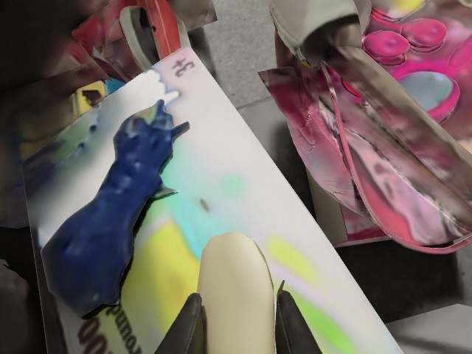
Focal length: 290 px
How much does the wrist need to advance for the fingertips to be even with the long narrow bar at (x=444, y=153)?
About 3.8 inches

Which way is the long narrow bar from the fingertips, left or right, and how far?
Right: 4.8 inches

